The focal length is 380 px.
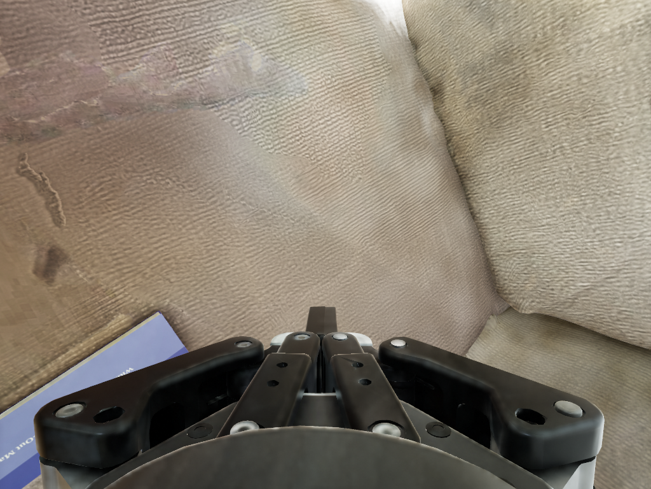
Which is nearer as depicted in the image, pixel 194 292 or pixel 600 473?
pixel 194 292

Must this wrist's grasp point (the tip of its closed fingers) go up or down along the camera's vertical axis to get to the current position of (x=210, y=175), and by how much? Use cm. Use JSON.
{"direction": "up", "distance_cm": 9.1}

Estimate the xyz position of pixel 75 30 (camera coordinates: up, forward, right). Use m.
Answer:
(0.136, 0.240, -0.160)

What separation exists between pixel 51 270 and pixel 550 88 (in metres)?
0.410

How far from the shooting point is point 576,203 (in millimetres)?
358

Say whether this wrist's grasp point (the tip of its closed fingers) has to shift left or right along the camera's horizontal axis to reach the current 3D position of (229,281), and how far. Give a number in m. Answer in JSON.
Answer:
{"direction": "left", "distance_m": 0.077}

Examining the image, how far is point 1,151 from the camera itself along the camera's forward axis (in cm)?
22.2

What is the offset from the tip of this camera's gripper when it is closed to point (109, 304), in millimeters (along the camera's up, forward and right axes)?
(-4, 92, -150)

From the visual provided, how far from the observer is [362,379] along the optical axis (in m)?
0.087

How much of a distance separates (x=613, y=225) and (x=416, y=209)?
7.02 inches

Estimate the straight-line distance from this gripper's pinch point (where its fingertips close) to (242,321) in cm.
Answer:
16.4

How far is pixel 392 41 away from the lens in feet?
1.247

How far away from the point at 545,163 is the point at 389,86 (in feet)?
0.556

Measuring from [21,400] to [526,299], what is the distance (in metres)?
0.497

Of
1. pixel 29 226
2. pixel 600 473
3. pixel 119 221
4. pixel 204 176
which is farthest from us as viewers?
pixel 600 473

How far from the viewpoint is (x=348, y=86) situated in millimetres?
348

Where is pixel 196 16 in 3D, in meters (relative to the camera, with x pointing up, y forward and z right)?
(0.168, 0.277, -0.095)

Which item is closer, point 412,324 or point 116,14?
point 116,14

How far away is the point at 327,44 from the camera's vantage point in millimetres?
334

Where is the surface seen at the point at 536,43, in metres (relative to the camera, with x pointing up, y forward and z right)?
(0.169, 0.315, 0.178)

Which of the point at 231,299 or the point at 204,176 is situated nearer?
the point at 204,176

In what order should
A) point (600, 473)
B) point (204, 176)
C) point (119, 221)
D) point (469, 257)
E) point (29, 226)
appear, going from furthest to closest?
point (469, 257) > point (600, 473) > point (204, 176) > point (119, 221) > point (29, 226)

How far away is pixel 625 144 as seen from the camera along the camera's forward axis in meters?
0.313

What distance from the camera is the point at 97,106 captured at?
245 millimetres

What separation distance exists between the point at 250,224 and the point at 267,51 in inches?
5.50

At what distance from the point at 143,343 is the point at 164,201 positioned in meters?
0.103

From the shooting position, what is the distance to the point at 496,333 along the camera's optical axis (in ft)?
1.656
